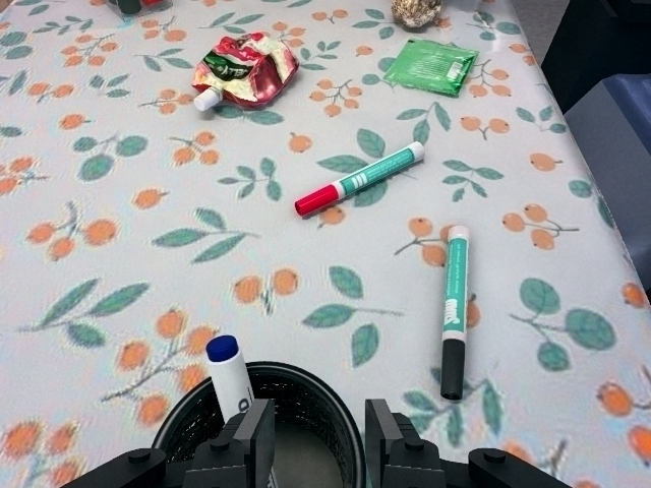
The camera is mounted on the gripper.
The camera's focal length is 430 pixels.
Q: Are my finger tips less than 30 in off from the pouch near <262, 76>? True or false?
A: true
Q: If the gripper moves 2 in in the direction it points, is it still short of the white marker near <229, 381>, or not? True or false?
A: false
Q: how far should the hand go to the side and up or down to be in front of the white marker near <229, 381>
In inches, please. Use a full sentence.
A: In the plane perpendicular to the gripper's axis, the tool must move to align with the white marker near <229, 381> by 1.5 in left and 0.4 in up.
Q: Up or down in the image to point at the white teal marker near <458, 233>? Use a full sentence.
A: To point straight at the white teal marker near <458, 233>, the robot's hand shifts in its camera picture up.
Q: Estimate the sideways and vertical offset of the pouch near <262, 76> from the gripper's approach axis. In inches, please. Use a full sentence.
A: To line the gripper up with the pouch near <262, 76> in its own frame, it should move 2.5 in left and 10.0 in up.
